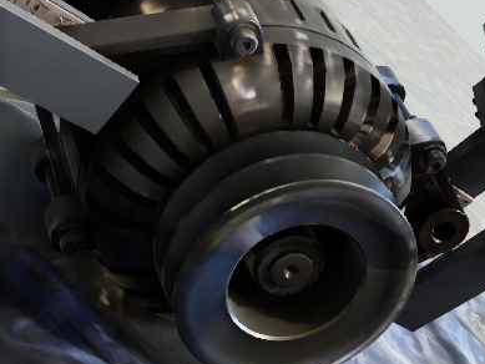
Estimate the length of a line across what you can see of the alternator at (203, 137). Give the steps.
Real size ≈ 13.5 cm
Edge pixels: (98, 261), (321, 0)
Size in pixels = √((321 - 98)² + (261 - 0)²) = 343 px
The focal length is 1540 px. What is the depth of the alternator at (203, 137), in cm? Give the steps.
Distance = focal length × real size / size in pixels = 1540 × 13.5 / 343 = 60.6 cm
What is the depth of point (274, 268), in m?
0.56
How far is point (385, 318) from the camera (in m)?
0.58
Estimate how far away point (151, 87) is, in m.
0.56
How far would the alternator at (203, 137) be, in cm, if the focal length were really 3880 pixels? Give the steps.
Distance = focal length × real size / size in pixels = 3880 × 13.5 / 343 = 152.7 cm
